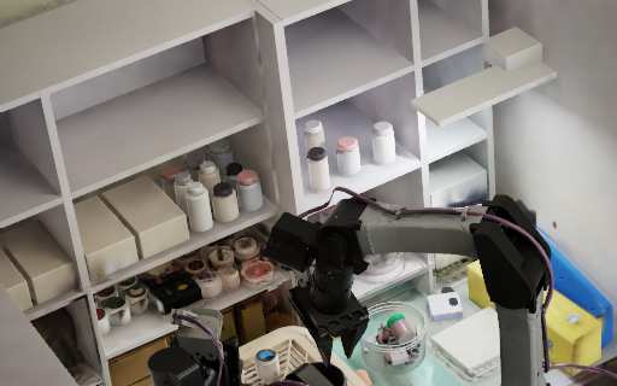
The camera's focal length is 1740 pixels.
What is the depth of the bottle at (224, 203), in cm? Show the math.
True size ~ 6.2 cm
Edges: (221, 182), (227, 221)
Apparent size = sqrt((227 - 221)**2 + (221 - 182)**2) = 39 px
Distance = focal length * true size / apparent size = 1740 * 6.2 / 39 = 276.6 cm
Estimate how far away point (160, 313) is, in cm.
274.0
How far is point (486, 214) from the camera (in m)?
2.29
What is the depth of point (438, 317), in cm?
285.1
